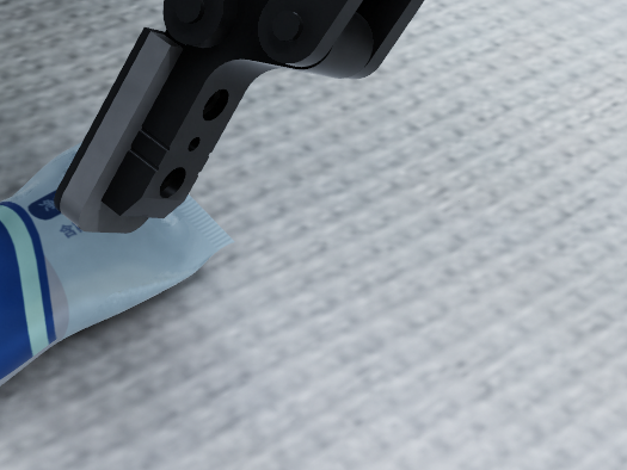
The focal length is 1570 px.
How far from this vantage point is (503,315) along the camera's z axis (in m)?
0.40

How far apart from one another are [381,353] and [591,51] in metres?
0.17

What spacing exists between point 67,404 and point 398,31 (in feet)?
0.41

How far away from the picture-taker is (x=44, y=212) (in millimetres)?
344

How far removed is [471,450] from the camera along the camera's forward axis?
0.36m

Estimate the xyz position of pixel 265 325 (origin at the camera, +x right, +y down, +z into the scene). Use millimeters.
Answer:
(-11, 21, 375)

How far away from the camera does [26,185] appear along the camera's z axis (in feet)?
1.20

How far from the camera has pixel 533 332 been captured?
39.3 cm

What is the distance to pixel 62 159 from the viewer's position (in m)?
0.37

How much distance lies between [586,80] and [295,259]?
5.40 inches

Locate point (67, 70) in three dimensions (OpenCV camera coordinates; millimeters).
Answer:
(-68, -45, 431)

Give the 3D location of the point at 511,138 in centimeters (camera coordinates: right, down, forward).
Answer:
(5.6, -2.8, 45.3)

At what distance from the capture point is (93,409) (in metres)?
0.34

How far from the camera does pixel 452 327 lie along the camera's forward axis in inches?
15.28

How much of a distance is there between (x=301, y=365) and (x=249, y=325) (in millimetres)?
16

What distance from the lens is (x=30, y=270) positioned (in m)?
0.33
